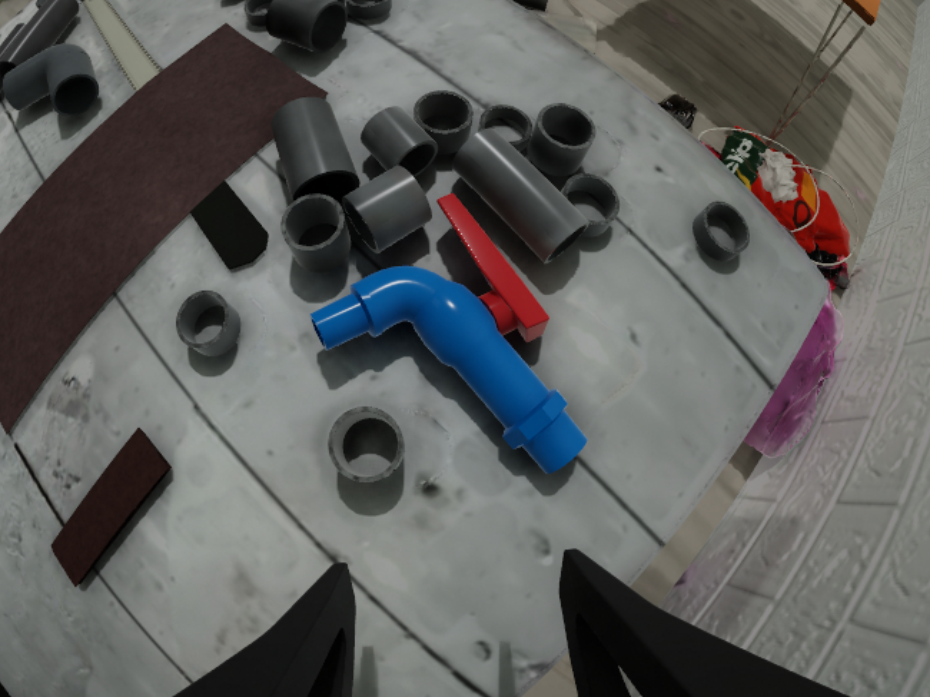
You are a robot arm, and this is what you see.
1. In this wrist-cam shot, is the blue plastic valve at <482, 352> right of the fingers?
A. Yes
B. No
A
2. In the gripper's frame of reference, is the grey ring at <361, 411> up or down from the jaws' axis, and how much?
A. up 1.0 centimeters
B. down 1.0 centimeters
A
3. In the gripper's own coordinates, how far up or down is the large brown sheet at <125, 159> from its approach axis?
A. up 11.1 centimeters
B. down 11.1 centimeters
A
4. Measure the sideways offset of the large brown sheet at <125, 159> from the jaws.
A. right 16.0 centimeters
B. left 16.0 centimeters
B
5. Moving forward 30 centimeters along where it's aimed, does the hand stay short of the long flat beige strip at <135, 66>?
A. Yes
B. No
B
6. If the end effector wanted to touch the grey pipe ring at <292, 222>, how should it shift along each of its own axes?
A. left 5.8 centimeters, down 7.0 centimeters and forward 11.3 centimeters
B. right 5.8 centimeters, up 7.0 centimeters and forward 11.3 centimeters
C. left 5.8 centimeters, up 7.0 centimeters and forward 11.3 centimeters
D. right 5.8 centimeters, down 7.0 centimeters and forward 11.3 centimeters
C
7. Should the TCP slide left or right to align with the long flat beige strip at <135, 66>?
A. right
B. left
B
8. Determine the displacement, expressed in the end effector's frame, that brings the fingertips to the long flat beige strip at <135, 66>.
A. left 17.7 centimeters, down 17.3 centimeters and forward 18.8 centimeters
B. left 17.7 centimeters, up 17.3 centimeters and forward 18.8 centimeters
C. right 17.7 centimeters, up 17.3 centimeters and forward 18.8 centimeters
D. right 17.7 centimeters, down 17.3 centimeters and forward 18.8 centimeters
B
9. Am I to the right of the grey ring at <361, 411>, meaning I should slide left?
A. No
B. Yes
B
